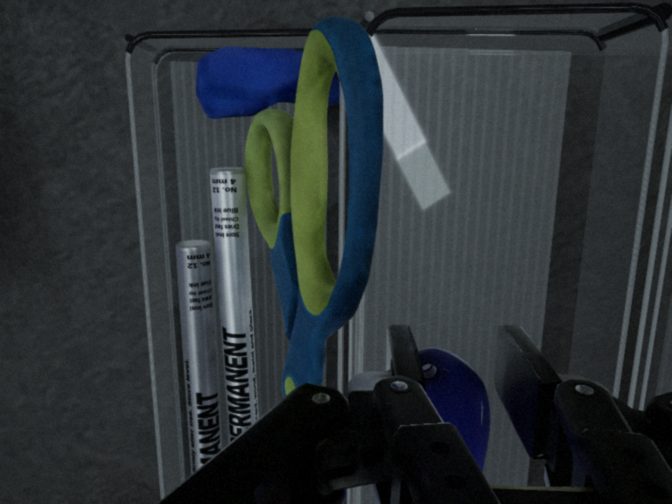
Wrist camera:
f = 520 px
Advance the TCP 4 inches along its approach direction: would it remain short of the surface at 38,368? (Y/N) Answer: N
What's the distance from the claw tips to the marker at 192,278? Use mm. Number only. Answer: 97
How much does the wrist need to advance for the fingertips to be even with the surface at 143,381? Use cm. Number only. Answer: 4.9
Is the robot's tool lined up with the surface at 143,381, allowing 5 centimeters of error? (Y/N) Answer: N
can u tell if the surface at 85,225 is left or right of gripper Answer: left
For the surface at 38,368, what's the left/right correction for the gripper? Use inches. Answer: left: 6.7
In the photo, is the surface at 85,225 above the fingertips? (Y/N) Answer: Y
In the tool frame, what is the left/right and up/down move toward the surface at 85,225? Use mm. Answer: left: 142 and up: 31
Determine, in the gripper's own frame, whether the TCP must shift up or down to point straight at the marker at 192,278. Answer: up
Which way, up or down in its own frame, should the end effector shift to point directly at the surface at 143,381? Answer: down
